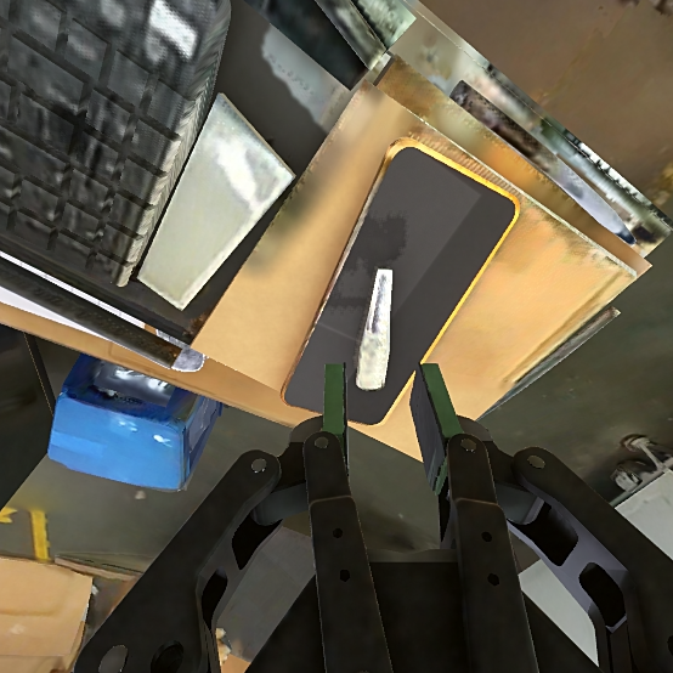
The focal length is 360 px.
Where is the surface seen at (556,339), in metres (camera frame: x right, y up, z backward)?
(0.152, -0.002, -0.242)

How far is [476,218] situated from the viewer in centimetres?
18.5

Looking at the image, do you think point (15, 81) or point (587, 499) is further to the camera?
point (15, 81)

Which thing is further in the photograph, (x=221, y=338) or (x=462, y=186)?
(x=221, y=338)

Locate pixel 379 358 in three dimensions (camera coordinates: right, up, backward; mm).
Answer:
(26, -13, -211)

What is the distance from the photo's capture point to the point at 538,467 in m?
0.103

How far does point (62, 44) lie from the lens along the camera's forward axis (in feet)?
0.460

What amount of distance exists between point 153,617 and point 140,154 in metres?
0.172

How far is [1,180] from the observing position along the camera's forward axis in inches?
6.70

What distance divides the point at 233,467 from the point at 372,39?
16.8 cm

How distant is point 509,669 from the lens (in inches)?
2.53

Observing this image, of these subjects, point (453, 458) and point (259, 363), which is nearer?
point (453, 458)

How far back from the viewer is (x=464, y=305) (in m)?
0.223

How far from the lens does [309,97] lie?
16.4cm

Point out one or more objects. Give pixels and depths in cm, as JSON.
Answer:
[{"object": "white tapered cylinder", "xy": [373, 332], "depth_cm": 20.5}]

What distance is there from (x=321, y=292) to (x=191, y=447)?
33.93 inches

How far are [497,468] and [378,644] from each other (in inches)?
2.42

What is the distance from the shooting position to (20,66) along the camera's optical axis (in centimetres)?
14.3
